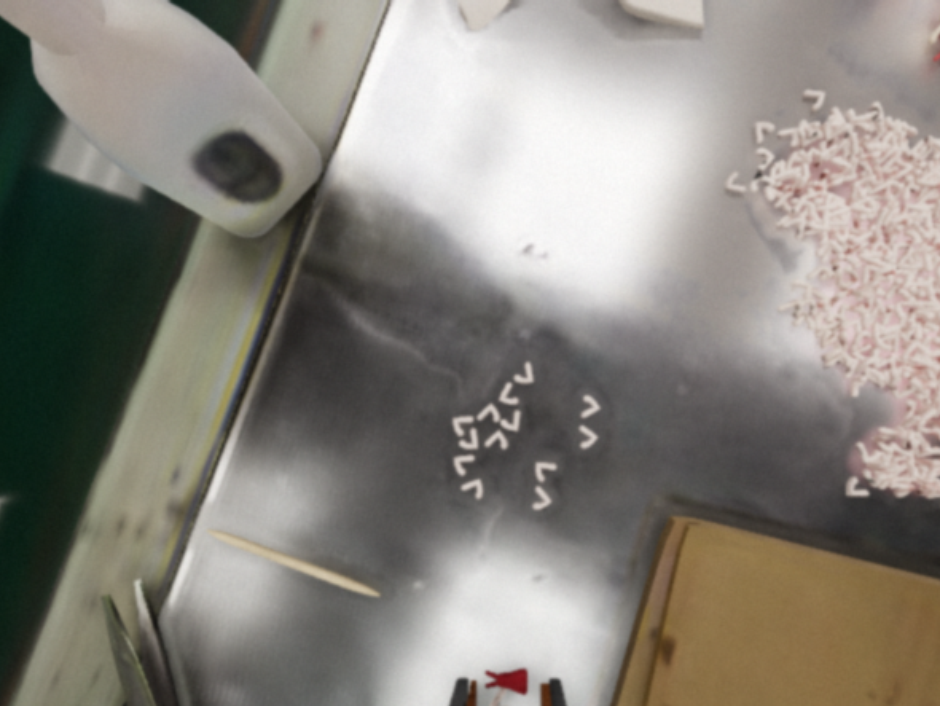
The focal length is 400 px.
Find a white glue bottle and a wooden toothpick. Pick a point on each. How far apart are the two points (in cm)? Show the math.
White glue bottle: pixel (101, 77), depth ≈ 8.4 cm
Wooden toothpick: pixel (344, 580), depth ≈ 14.1 cm
Gap in the image plane ≈ 13.8 cm
Depth gap = 14.1 - 8.4 = 5.7 cm
Straight-line distance = sqrt(gap in the image plane^2 + depth gap^2) = sqrt(13.8^2 + 5.7^2) = 14.9 cm
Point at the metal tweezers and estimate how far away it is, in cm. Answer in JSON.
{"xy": [147, 686], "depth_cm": 13.5}
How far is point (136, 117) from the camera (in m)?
0.09
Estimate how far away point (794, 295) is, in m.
0.14
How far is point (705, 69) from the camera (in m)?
0.15
